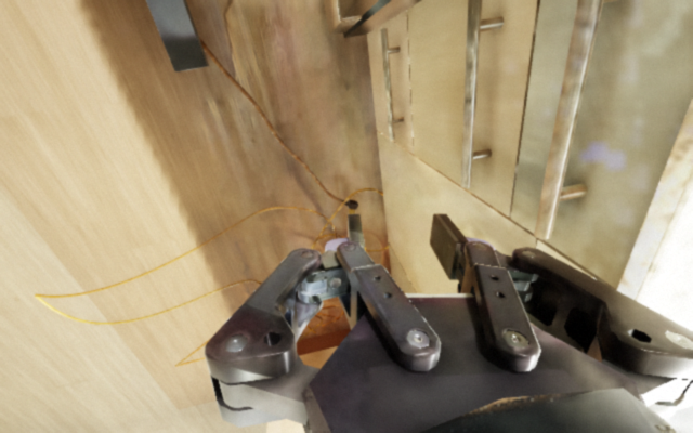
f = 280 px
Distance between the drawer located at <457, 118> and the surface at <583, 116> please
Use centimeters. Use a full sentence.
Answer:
The vector from the drawer located at <457, 118> to the surface at <583, 116> has a length of 18.3 centimeters.
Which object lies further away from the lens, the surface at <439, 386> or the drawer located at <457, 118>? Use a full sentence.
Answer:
Between the drawer located at <457, 118> and the surface at <439, 386>, the one that lies farther from the camera is the drawer located at <457, 118>.
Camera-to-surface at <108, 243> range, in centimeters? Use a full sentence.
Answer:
Seen from the camera, the surface at <108, 243> lies at a depth of 96.7 centimeters.
